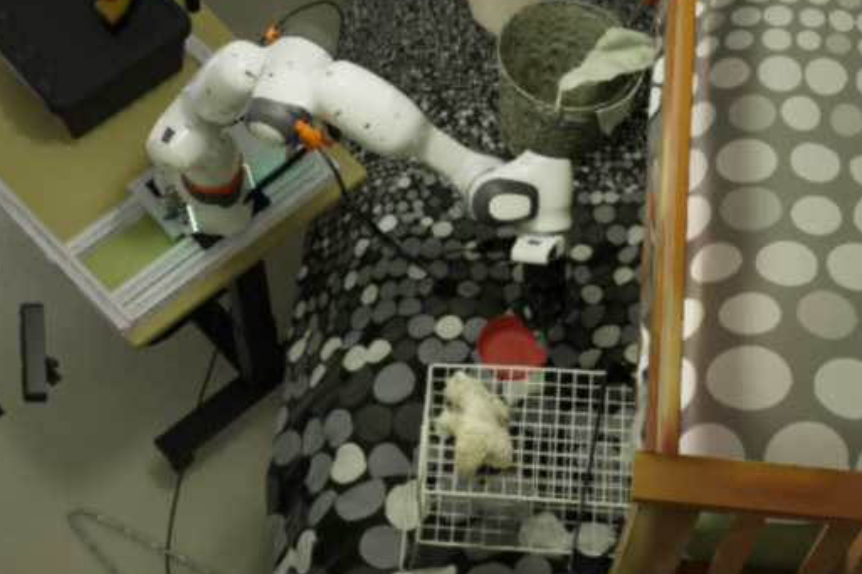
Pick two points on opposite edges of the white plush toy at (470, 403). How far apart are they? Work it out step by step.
Real span ≈ 15.0 cm
Opposite edges: (462, 372), (484, 459)
Span in pixels = √((484 − 462)² + (459 − 372)²) = 90 px
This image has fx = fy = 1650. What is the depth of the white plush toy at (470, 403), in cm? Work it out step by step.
Depth = focal length × real span ÷ span in pixels = 1650 × 15.0 ÷ 90 = 275.0 cm
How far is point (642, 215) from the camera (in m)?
3.325
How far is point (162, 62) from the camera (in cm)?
341.9
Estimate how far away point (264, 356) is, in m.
3.767
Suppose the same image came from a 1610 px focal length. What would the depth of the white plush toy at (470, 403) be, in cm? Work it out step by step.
Depth = focal length × real span ÷ span in pixels = 1610 × 15.0 ÷ 90 = 268.3 cm
